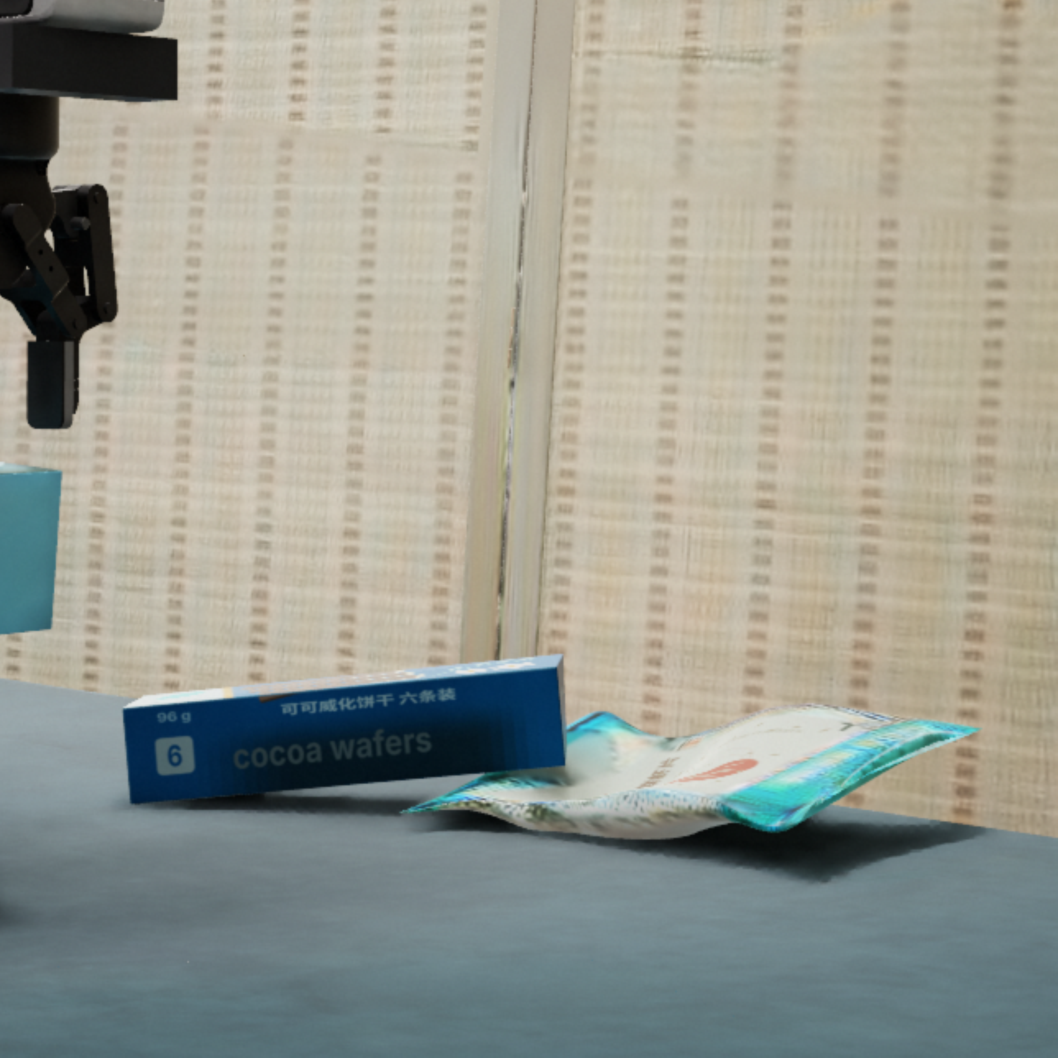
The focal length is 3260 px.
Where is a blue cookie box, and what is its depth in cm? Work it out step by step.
Location: (493, 699)
Edges: (126, 749), (564, 709)
Span in the image = √((564 − 126)² + (749 − 709)²) = 440 px
True span ≈ 20.7 cm
Depth = focal length × true span / span in the image = 3260 × 20.7 / 440 = 153.4 cm
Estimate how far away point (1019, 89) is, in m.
1.684
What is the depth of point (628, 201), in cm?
182.7
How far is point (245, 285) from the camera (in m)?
1.984
